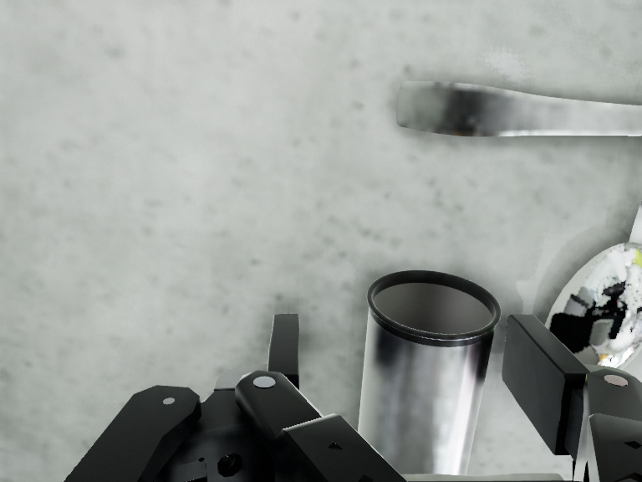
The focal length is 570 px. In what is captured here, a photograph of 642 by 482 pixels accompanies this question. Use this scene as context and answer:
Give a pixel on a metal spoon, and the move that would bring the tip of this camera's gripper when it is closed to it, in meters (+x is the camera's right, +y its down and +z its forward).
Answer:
(522, 110), offset (0.025, -0.060, -0.033)

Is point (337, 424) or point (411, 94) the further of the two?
point (411, 94)

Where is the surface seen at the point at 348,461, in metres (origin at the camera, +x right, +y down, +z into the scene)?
(0.004, 0.033, 0.086)

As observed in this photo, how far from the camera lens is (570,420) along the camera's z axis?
0.422ft

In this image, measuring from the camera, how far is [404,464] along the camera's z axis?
0.147 m

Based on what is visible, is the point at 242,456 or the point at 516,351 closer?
the point at 242,456

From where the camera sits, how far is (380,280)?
15.3cm

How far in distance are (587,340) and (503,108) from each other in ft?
0.221

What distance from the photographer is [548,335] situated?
0.147m

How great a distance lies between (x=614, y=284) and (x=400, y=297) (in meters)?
0.056

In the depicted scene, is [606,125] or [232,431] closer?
[232,431]

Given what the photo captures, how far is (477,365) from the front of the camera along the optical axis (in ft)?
0.450

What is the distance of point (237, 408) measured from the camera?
0.117 meters

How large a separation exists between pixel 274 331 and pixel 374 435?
3.8cm

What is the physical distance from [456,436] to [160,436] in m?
0.079

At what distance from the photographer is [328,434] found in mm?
92

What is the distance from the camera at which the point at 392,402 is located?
0.142 m

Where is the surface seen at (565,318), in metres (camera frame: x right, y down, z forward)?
(0.068, 0.021, 0.157)
